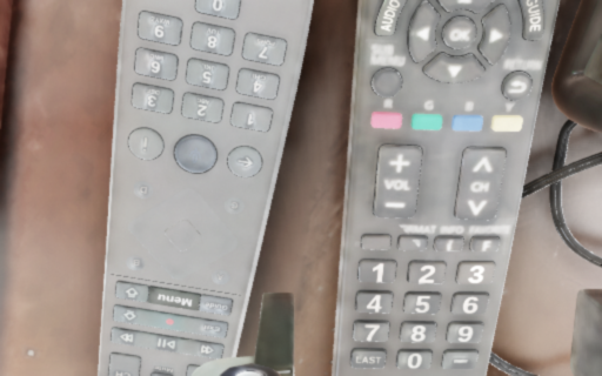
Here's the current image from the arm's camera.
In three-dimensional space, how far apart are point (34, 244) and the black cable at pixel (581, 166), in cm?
approximately 17.5 cm
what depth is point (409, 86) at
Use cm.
approximately 17.6 cm
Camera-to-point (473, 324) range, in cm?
approximately 20.8 cm
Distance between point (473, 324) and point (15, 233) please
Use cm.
approximately 14.9 cm
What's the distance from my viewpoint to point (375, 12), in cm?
approximately 16.8 cm
